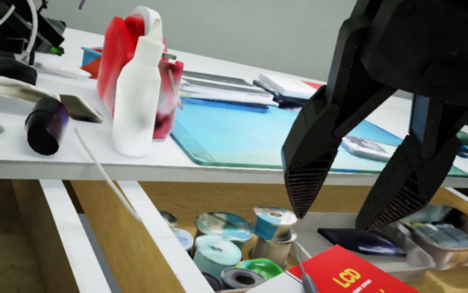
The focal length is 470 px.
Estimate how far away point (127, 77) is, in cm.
40.7
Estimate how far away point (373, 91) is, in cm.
26.8
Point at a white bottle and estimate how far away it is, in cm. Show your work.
Location: (133, 119)
Endpoints: (128, 155), (141, 62)
Span in pixels = √((141 − 128)² + (155 − 62)²) = 94 px
Physical span ≈ 8.4 cm
Distance from the camera = focal length × physical span / span in pixels = 470 × 8.4 / 94 = 42.0 cm
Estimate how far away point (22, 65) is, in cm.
50.5
